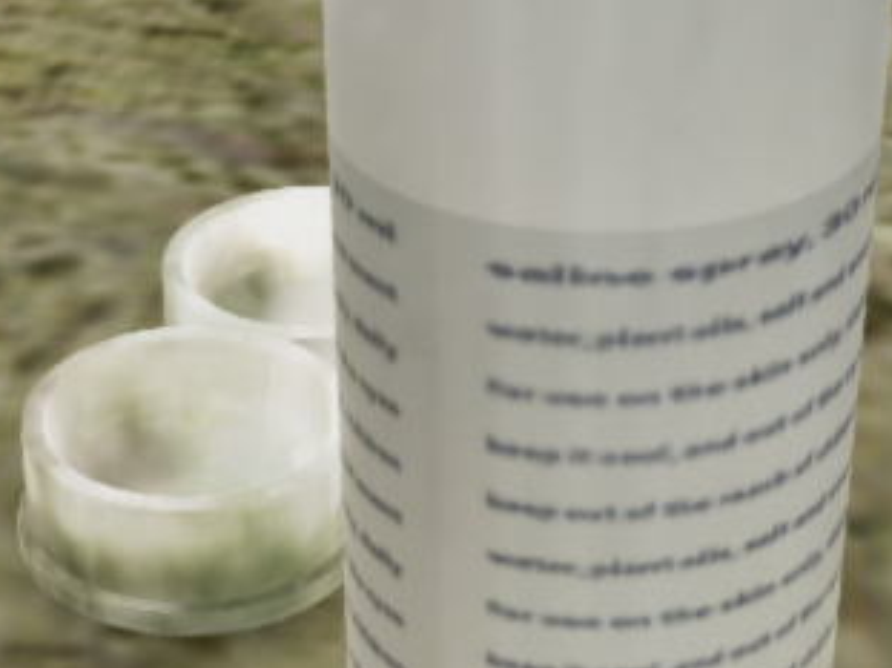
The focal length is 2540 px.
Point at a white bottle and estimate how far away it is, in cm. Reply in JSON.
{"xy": [695, 133], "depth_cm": 14.4}
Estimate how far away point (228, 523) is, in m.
0.220
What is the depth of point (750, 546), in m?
0.161
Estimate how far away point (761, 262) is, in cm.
15.0
